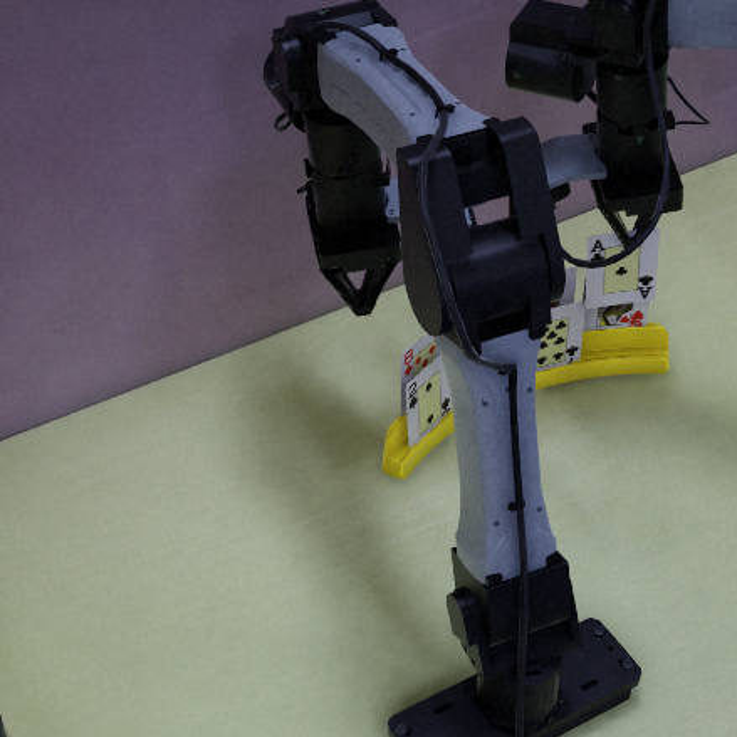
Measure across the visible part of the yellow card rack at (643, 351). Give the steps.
Actual size ~ 4.6 cm
Edges: (598, 329), (603, 375)
Size in the image = sqrt((603 - 598)**2 + (375 - 329)**2) = 46 px
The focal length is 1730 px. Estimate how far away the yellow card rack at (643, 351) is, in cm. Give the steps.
Depth = focal length * actual size / size in the image = 1730 * 4.6 / 46 = 173.0 cm
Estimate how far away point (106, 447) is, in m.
1.561
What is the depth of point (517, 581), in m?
1.238
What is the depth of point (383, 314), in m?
1.692
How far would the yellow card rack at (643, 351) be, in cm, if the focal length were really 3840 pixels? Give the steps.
Depth = focal length * actual size / size in the image = 3840 * 4.6 / 46 = 384.0 cm
